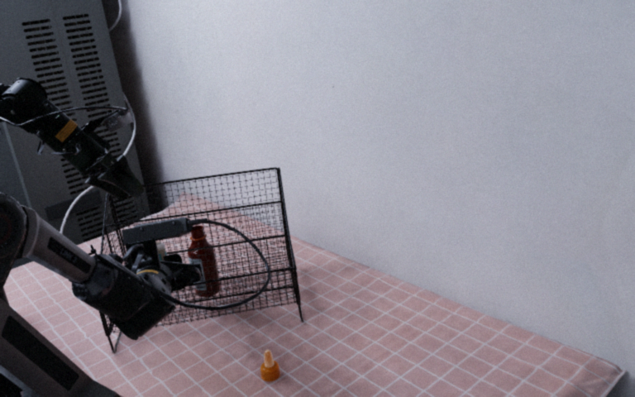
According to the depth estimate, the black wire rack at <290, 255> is 110.3 centimetres from the camera.
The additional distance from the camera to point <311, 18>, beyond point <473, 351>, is 18.8 centimetres.
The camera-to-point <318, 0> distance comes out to 111.4 centimetres.
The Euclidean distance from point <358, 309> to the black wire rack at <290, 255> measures 16.7 centimetres.
